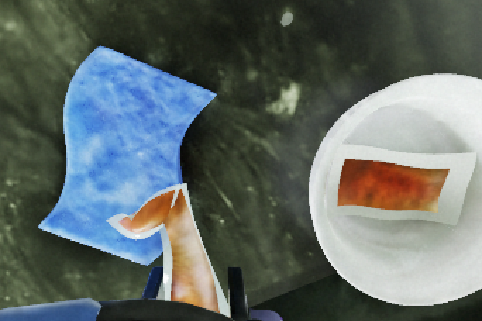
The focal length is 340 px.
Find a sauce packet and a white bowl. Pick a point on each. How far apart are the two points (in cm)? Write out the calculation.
Sauce packet: at (354, 180), depth ≈ 20.4 cm
White bowl: at (382, 251), depth ≈ 20.6 cm
Difference across the image ≈ 4.7 cm
Depth difference = 20.6 - 20.4 = 0.2 cm
Straight-line distance = sqrt(difference across the image^2 + depth difference^2) = sqrt(4.7^2 + 0.2^2) = 4.7 cm
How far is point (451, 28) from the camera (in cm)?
20.2
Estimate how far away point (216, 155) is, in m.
0.210
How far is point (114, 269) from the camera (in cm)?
22.1
